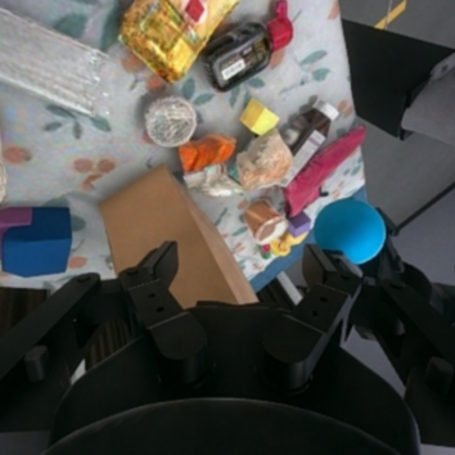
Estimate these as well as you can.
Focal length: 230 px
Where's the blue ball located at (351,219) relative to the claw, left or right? Right
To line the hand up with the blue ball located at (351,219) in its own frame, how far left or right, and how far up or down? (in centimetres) 9.2 centimetres to the right / 1.1 centimetres up
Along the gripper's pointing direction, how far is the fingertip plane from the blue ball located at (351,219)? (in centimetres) Around 4.5 centimetres
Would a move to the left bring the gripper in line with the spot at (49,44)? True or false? True
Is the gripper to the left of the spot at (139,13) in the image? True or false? False
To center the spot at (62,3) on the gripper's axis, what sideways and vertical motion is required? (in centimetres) 14.1 centimetres to the left / 17.9 centimetres up
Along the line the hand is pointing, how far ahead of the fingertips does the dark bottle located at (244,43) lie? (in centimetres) Around 13.2 centimetres
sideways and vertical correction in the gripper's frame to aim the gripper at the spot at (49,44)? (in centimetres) 14.3 centimetres to the left / 14.3 centimetres up
